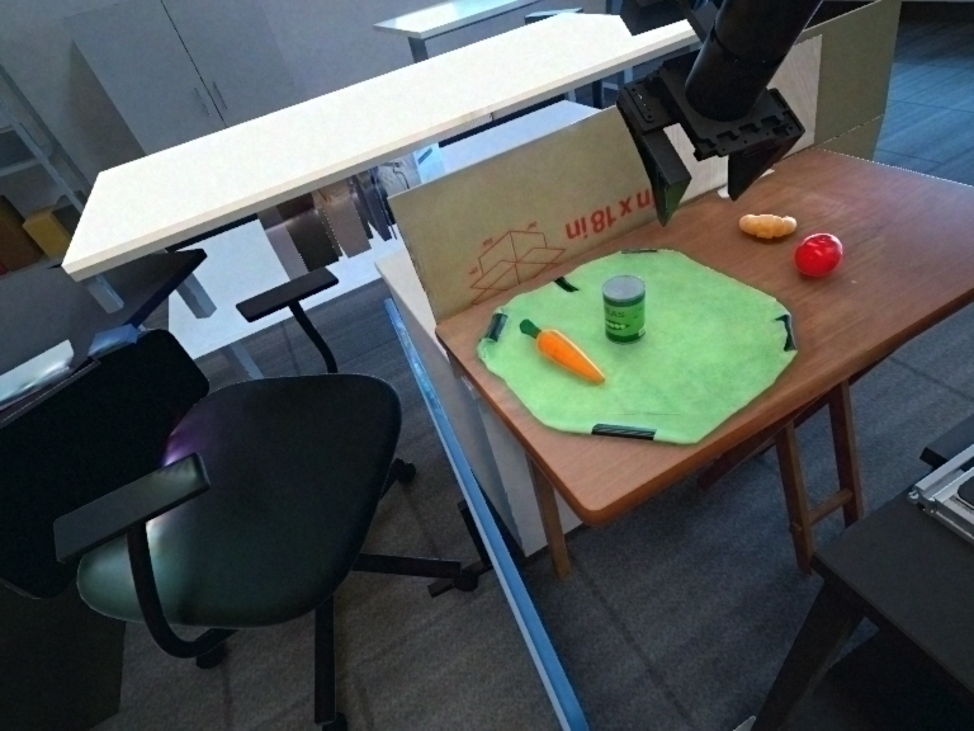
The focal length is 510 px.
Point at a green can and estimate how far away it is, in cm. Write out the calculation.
Pixel: (625, 301)
Endpoints: (623, 275), (623, 344)
Apparent span = 344 - 275 = 69 px
Real span ~ 7.3 cm
Depth = focal length * real span / apparent span = 510 * 7.3 / 69 = 54.0 cm
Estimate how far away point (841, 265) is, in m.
0.581
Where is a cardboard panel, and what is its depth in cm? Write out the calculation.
Pixel: (501, 215)
Endpoints: (502, 151), (550, 270)
Apparent span = sqrt((550 - 502)**2 + (270 - 151)**2) = 128 px
Real span ~ 16.8 cm
Depth = focal length * real span / apparent span = 510 * 16.8 / 128 = 66.9 cm
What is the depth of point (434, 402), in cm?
54.6
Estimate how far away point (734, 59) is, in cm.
36.3
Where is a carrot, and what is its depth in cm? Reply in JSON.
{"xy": [559, 347], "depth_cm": 53.7}
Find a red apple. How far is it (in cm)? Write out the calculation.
Pixel: (822, 250)
Endpoints: (818, 233), (818, 275)
Apparent span = 275 - 233 = 42 px
Real span ~ 4.6 cm
Depth = focal length * real span / apparent span = 510 * 4.6 / 42 = 55.9 cm
